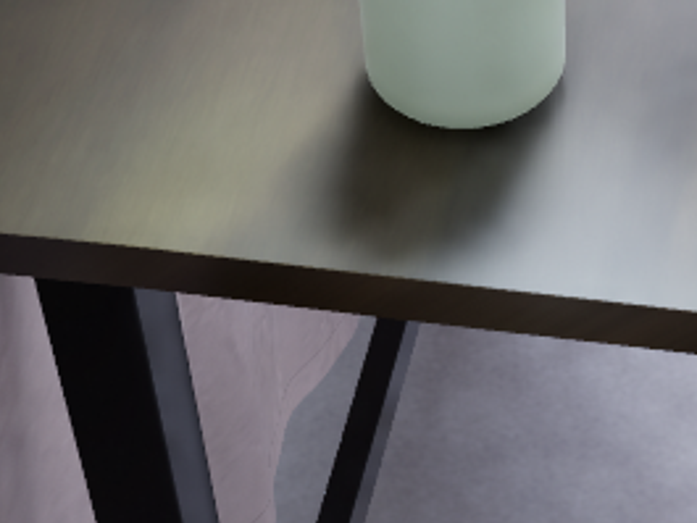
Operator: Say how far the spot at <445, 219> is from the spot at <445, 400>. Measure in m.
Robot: about 0.9 metres
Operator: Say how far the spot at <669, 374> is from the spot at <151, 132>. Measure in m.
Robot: about 0.9 metres
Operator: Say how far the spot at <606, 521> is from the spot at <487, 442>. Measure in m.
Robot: about 0.1 metres
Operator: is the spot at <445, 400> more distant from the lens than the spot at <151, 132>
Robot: yes
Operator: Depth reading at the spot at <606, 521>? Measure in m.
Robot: about 1.6 metres
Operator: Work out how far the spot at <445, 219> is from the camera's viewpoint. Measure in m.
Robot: about 0.8 metres
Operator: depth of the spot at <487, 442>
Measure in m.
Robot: about 1.7 metres
